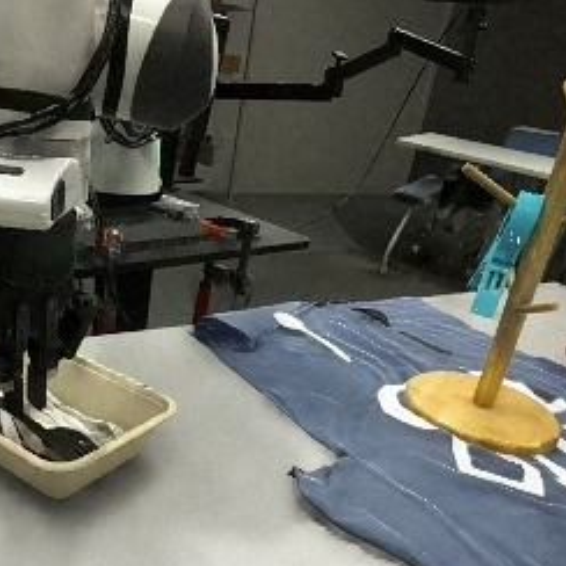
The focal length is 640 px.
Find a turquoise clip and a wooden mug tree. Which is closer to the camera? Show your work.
Turquoise clip: at (511, 244), depth: about 62.1 cm
Wooden mug tree: at (530, 421), depth: about 68.7 cm
Comparison: 62.1 < 68.7
Closer to the camera: turquoise clip
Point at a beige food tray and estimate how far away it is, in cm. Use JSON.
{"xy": [114, 395], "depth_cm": 59.0}
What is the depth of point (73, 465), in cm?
45.7
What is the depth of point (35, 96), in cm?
39.9
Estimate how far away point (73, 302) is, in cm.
53.5
